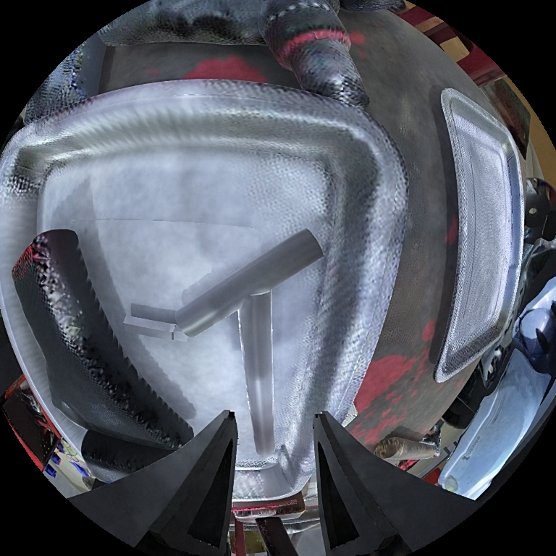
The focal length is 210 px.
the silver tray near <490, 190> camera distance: 5.1 inches
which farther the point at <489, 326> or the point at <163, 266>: The point at <489, 326>
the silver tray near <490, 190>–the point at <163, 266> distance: 12.0 inches
